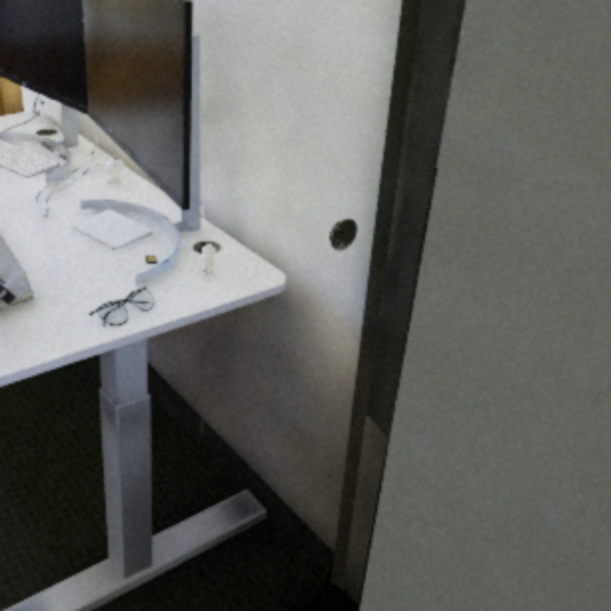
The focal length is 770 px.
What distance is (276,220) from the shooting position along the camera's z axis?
1.645m

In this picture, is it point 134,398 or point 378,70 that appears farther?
point 134,398

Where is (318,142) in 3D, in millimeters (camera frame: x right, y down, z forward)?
(21, -309, 1468)

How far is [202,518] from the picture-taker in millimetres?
1977

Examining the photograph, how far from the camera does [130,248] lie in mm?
1664

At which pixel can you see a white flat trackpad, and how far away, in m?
(118, 226), 1.730 m

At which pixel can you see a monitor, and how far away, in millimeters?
(148, 122), 1465 millimeters

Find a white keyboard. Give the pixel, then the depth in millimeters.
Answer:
[34,162], 2029 millimeters

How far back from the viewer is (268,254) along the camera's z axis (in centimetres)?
170.5

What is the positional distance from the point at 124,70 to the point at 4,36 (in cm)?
68.3

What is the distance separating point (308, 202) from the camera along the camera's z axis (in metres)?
1.542

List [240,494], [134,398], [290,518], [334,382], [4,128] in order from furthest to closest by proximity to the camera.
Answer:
[4,128], [240,494], [290,518], [334,382], [134,398]

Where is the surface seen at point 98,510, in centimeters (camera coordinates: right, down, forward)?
(-55.8, 55.2, 201.2)

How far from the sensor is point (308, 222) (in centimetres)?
156.0

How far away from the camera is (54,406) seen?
2.358m

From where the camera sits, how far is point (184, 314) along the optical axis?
1.451m

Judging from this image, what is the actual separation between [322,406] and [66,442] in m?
0.930

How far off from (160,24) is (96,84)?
0.464m

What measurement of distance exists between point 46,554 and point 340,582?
2.405 feet

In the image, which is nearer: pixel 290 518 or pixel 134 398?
pixel 134 398
